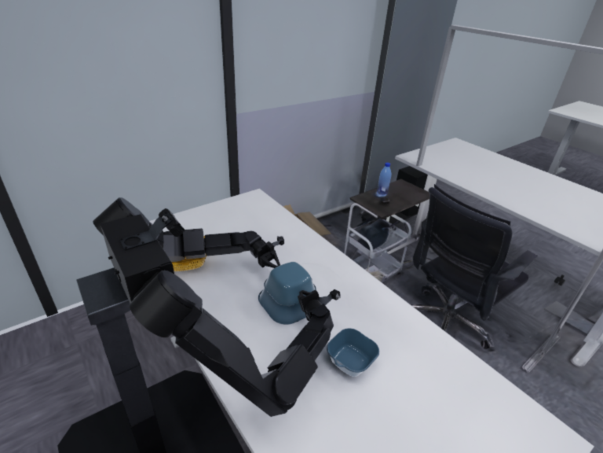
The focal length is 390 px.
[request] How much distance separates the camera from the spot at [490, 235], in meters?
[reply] 1.85
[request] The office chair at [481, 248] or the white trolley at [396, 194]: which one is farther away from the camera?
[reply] white trolley
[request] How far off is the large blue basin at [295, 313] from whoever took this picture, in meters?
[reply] 1.43
